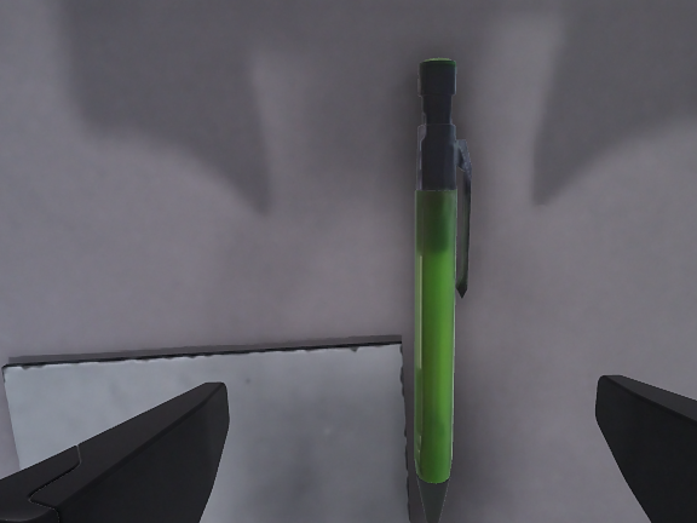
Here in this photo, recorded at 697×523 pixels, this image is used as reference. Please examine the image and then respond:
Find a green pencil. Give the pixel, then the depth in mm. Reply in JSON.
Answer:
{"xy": [430, 421], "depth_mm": 158}

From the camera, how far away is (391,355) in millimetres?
162

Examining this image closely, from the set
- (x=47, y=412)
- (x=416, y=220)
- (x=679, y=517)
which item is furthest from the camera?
(x=47, y=412)

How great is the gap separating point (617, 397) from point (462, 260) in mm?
63

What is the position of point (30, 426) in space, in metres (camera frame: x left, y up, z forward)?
(0.106, -0.055, 0.171)

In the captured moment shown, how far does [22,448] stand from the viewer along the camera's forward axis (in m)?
0.17

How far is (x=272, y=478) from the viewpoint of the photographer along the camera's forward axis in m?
0.17

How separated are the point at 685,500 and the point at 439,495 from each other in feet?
0.32

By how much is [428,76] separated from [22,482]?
12.4 cm

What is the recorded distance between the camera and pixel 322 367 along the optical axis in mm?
164

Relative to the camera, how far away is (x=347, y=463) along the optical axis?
6.74 inches

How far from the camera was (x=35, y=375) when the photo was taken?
167 mm

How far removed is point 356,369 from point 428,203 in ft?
0.19

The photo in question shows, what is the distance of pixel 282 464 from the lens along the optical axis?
0.564ft

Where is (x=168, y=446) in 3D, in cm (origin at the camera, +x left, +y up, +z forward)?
(2.8, -2.9, 8.1)

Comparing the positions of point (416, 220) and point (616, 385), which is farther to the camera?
point (416, 220)

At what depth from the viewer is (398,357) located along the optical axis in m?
0.16

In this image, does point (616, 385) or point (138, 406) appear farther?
point (138, 406)
